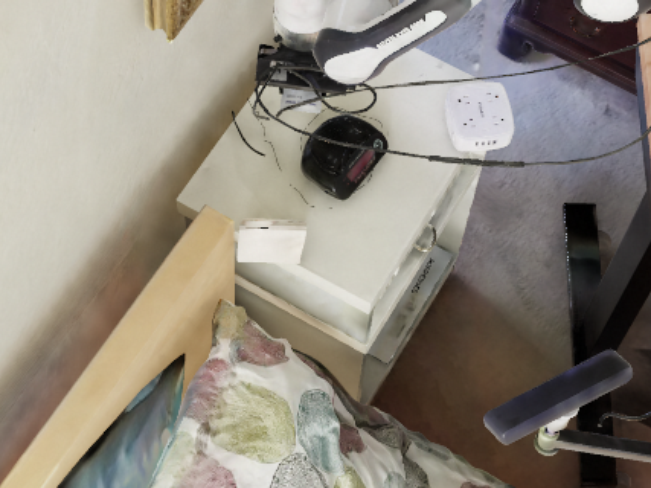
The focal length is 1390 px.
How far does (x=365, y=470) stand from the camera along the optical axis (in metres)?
2.20

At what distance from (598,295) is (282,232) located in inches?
30.56

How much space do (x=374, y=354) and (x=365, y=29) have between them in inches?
40.19

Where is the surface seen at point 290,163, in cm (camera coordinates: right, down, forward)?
(-5.7, -13.0, 225.7)

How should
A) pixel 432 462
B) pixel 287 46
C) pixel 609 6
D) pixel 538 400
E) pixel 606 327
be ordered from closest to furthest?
pixel 538 400, pixel 609 6, pixel 287 46, pixel 432 462, pixel 606 327

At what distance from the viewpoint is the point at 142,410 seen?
2.12 meters

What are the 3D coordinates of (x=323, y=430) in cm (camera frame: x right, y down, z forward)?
(-0.2, 28.8, 213.6)

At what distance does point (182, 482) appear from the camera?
6.535ft

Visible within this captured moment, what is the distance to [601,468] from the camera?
8.550 ft

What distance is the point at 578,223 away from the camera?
9.326 feet

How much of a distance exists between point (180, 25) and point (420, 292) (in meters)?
1.11

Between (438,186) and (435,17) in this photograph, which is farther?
(438,186)

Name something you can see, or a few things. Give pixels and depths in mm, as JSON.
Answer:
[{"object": "white power outlet box", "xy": [468, 128], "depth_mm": 2246}]

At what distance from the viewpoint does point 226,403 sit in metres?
2.08

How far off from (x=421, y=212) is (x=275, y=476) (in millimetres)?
491

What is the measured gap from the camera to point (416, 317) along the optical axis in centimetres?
279.0

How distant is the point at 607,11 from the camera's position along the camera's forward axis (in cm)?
168.4
